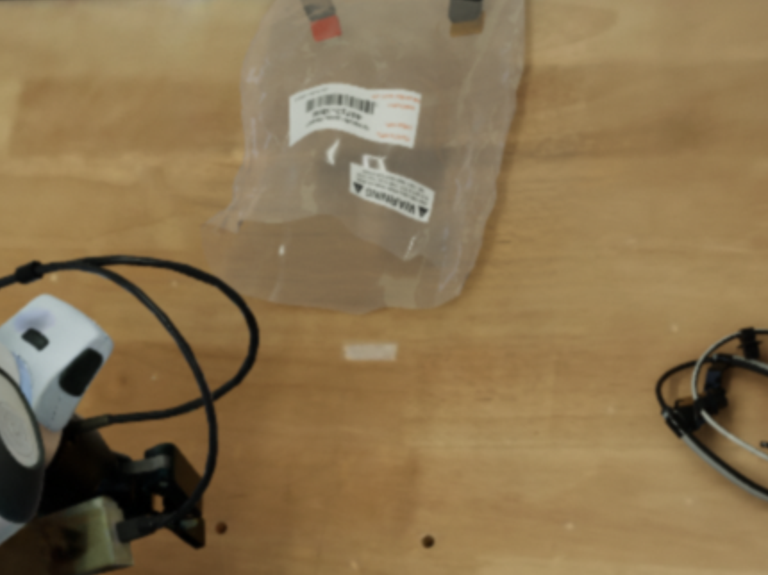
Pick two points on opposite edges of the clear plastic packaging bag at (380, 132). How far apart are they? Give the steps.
True size ~ 20.7 cm
Edges: (241, 101), (501, 159)
Size in the image = sqrt((501 - 241)**2 + (159 - 101)**2) = 266 px
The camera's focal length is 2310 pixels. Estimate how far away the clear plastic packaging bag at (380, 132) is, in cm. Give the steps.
Distance from the camera = focal length * true size / size in the image = 2310 * 20.7 / 266 = 179.8 cm
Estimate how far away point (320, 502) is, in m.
1.686
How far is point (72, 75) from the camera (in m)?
1.895
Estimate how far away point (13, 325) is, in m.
1.420
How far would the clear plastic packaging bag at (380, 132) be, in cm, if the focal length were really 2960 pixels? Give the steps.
Distance from the camera = focal length * true size / size in the image = 2960 * 20.7 / 266 = 230.3 cm
